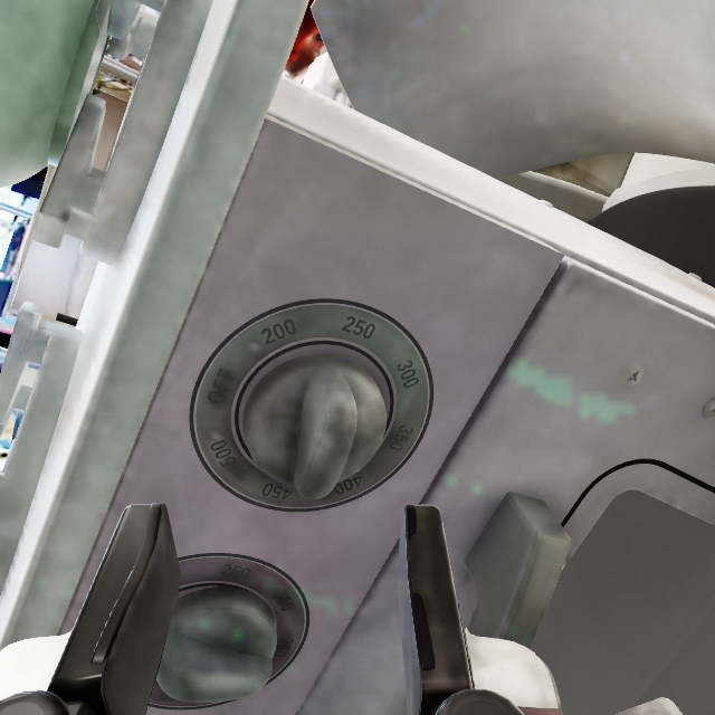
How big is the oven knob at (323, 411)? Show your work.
Actual size ≈ 3.4 cm
Endpoints: (263, 471), (365, 370)
Size in pixels = √((365 − 263)² + (471 − 370)²) = 144 px
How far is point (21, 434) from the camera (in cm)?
23.5
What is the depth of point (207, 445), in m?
0.164
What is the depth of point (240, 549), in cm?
18.1
